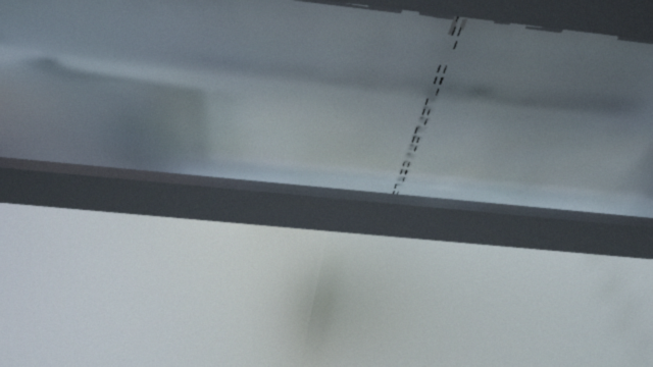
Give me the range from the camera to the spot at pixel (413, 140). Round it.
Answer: 37 inches.
